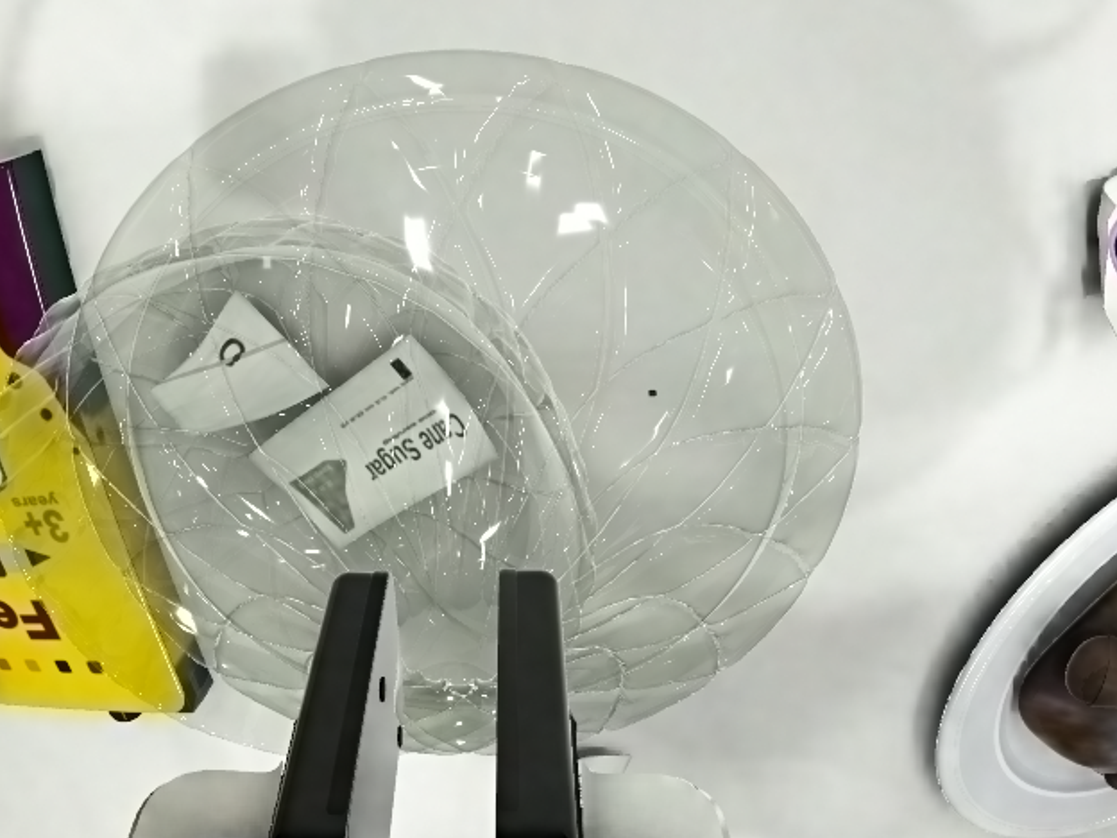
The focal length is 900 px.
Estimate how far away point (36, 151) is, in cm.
18.4
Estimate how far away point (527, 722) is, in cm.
7.3
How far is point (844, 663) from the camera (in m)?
0.251
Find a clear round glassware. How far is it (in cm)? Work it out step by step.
Pixel: (394, 348)
Opposite edges: (397, 642), (560, 62)
Size in the image = sqrt((560 - 397)^2 + (642 - 62)^2) = 602 px
Real size: about 7.3 cm
Depth = focal length * real size / size in the image = 900 * 7.3 / 602 = 10.9 cm
